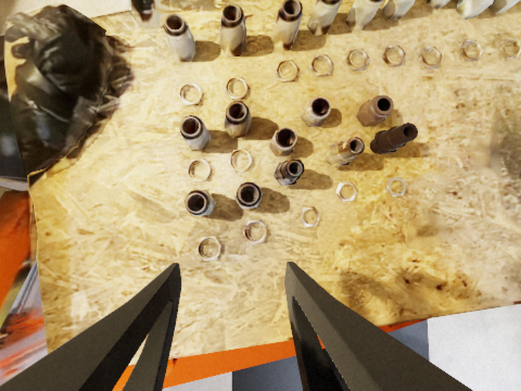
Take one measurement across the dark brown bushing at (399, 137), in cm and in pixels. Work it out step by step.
True span: about 5.1 cm
Endpoints: (370, 146), (417, 132)
Span in pixels = sqrt((417 - 370)^2 + (146 - 132)^2) = 49 px
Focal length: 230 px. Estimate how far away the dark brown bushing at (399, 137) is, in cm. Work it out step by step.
Depth = focal length * true span / span in pixels = 230 * 5.1 / 49 = 23.9 cm
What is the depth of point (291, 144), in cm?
24.1
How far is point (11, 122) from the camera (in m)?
0.340
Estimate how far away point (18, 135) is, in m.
0.227
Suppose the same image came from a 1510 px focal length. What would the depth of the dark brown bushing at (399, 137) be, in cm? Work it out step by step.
Depth = focal length * true span / span in pixels = 1510 * 5.1 / 49 = 157.2 cm
